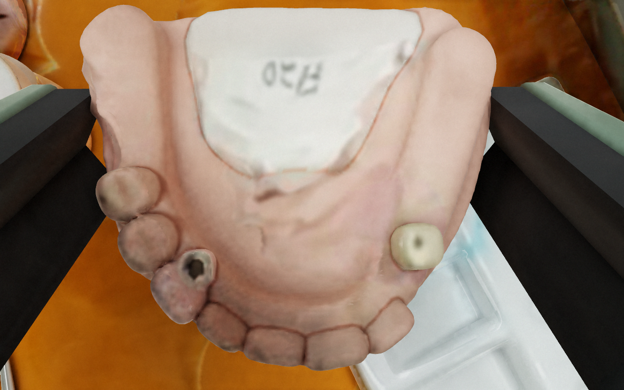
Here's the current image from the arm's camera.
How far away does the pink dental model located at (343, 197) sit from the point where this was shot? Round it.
Roughly 8 cm from the viewpoint.
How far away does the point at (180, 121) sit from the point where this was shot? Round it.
Roughly 8 cm from the viewpoint.
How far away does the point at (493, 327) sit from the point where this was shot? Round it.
Roughly 20 cm from the viewpoint.
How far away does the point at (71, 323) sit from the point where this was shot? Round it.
Roughly 21 cm from the viewpoint.
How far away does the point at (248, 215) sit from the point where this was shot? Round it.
Roughly 8 cm from the viewpoint.
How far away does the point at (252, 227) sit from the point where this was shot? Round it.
Roughly 8 cm from the viewpoint.
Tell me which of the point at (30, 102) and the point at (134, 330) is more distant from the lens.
Probably the point at (134, 330).
